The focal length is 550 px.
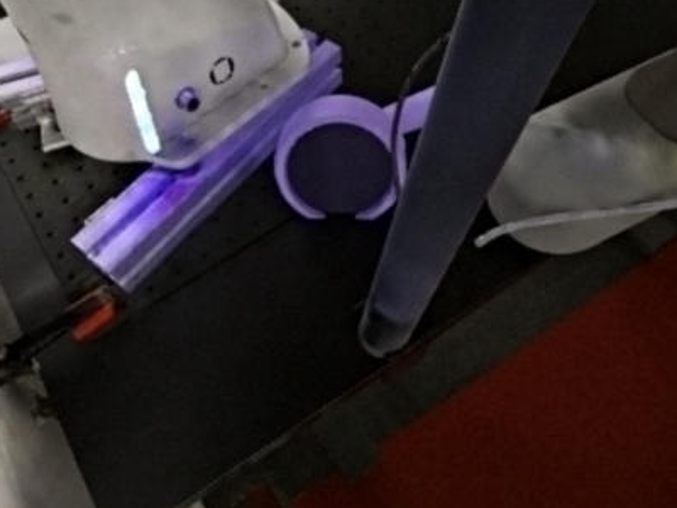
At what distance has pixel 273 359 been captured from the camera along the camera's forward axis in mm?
426

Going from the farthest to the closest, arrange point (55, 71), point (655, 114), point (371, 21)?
point (371, 21) → point (655, 114) → point (55, 71)

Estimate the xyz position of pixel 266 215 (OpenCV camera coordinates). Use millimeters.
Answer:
(-63, -33, 479)

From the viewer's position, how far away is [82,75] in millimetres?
373

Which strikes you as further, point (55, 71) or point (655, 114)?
point (655, 114)

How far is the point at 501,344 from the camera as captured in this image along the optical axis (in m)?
1.194

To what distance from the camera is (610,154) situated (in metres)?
0.402

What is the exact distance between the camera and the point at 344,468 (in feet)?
3.293

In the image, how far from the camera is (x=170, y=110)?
1.371ft

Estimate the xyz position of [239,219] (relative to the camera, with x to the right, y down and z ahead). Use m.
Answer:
(-0.087, -0.030, 0.479)

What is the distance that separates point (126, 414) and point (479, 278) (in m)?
0.293

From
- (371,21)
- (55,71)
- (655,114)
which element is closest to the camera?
(55,71)

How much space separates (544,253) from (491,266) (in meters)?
0.045

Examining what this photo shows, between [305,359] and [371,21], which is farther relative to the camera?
[371,21]

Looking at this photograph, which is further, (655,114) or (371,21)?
(371,21)

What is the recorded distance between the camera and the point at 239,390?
1.364 feet

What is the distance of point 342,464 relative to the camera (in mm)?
1006

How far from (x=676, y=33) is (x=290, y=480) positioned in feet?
3.095

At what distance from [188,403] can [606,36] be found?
530mm

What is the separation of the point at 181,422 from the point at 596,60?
508mm

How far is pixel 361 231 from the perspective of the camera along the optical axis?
18.73 inches

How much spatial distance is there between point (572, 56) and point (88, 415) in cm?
54.7

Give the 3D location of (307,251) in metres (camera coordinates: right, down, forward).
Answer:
(-0.027, -0.002, 0.469)
